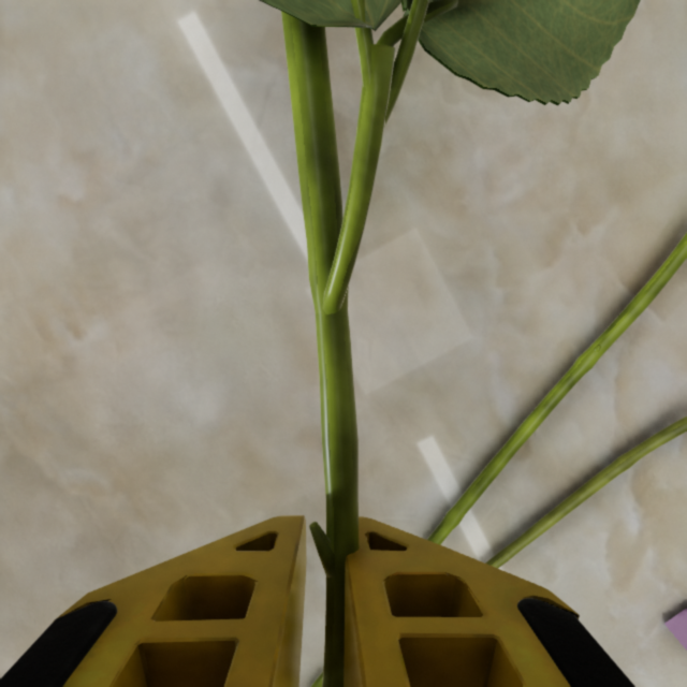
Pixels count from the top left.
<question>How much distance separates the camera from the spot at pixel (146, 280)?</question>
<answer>The depth is 19.0 cm.</answer>
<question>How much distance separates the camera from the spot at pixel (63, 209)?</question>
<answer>The depth is 18.5 cm.</answer>
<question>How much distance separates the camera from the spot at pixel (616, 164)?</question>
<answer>The depth is 18.2 cm.</answer>
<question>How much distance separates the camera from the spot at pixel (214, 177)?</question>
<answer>The depth is 18.3 cm.</answer>
